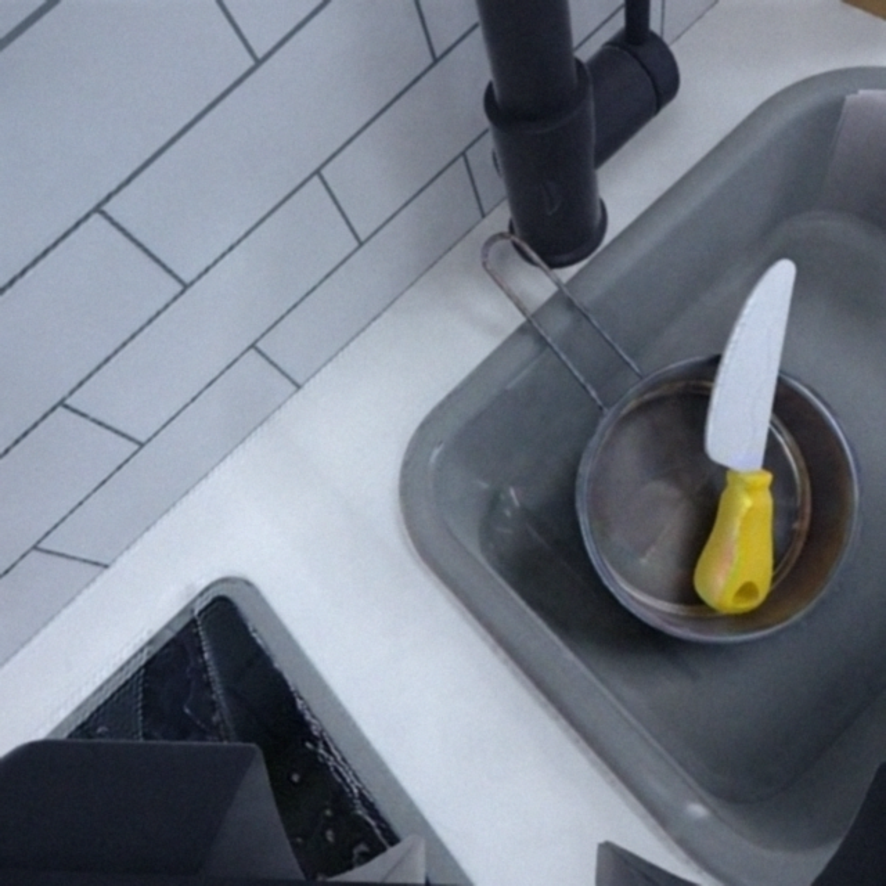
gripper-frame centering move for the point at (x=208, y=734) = 0.095m left; 0.035m down
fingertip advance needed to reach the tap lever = 0.140m
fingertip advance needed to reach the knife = 0.122m
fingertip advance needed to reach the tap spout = 0.093m
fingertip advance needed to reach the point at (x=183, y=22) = 0.064m
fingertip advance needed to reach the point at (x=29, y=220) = 0.054m
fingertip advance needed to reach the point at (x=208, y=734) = 0.068m
